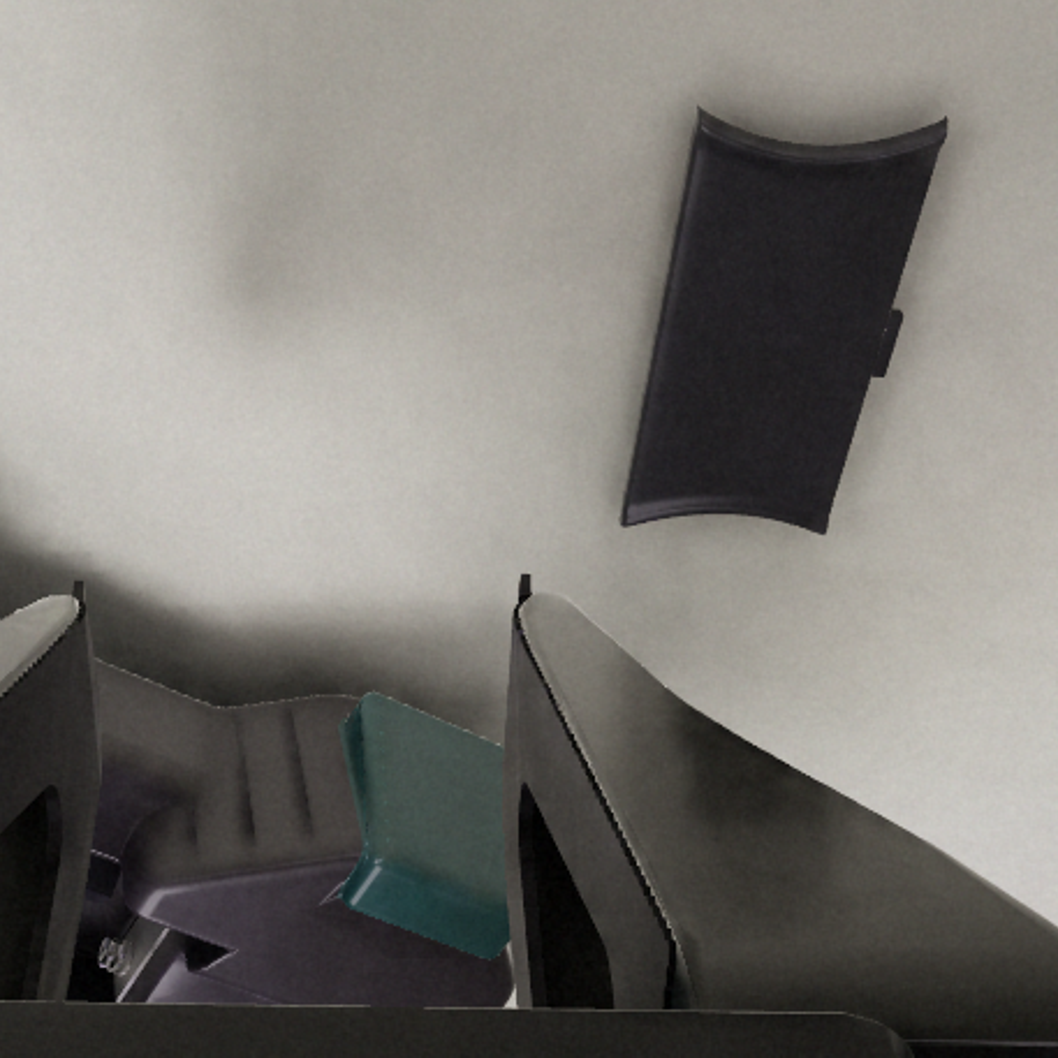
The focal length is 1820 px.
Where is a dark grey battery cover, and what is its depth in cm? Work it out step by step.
Pixel: (753, 325)
Opposite edges: (660, 298), (895, 342)
Span in the image = sqrt((895 - 660)**2 + (342 - 298)**2) = 239 px
Actual span ~ 2.4 cm
Distance from the camera = focal length * actual span / span in the image = 1820 * 2.4 / 239 = 18.3 cm
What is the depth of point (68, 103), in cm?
16.2
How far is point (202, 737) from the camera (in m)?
0.206
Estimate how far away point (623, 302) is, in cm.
17.7
